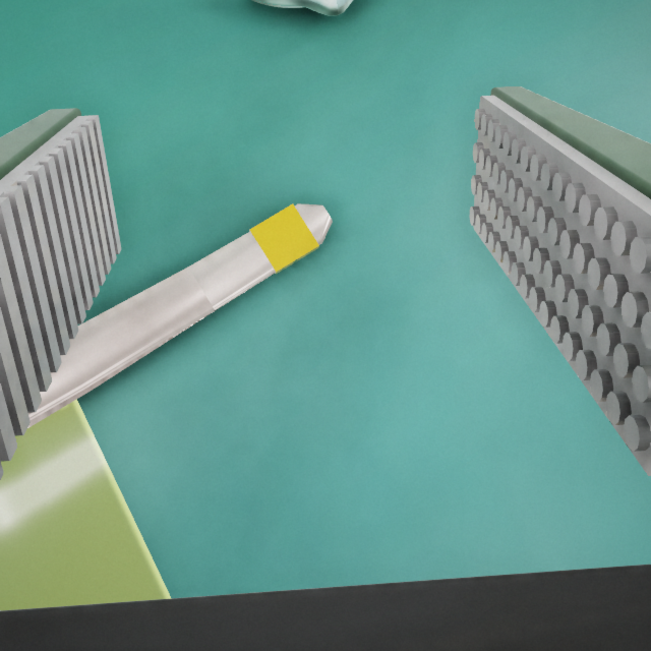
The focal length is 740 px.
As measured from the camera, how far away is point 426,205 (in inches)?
5.92

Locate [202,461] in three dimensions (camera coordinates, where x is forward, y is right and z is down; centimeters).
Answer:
(14.5, -2.4, 2.7)

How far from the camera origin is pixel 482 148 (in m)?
0.115

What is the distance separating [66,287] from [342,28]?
0.294 ft

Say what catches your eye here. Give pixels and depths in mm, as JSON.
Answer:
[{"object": "silver tweezers", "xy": [105, 340], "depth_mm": 138}]

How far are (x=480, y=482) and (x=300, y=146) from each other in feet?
0.250

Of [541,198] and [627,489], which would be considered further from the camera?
[627,489]

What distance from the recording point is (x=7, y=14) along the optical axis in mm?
150

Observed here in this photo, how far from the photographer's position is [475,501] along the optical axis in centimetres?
14.7

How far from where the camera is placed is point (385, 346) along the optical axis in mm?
148

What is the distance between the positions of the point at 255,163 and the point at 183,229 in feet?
0.065

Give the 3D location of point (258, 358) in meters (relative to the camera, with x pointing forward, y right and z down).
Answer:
(0.147, -0.013, 0.007)

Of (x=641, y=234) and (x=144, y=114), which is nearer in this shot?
(x=641, y=234)

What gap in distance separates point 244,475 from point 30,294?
0.076 meters

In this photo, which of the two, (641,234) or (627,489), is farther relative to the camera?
(627,489)

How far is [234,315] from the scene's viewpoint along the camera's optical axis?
148 millimetres

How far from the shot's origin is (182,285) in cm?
14.3

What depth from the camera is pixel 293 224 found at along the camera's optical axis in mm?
146
